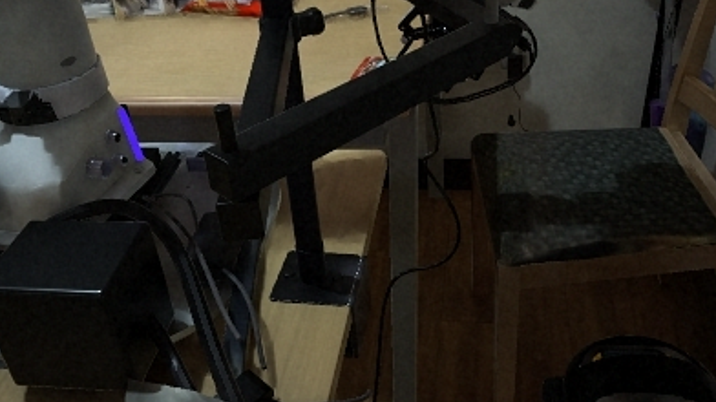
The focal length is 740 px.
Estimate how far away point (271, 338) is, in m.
0.692
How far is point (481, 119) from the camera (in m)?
2.142
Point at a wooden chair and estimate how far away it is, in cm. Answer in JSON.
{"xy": [640, 181], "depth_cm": 138.8}
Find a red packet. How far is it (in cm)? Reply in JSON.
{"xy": [231, 8], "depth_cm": 150.6}
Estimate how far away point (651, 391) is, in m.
1.244
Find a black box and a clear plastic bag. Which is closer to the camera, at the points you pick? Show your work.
Black box: pixel (106, 271), depth: about 60.2 cm
Clear plastic bag: pixel (168, 2), depth: about 154.5 cm
Compare the depths: 60.2 < 154.5
Closer to the camera: black box
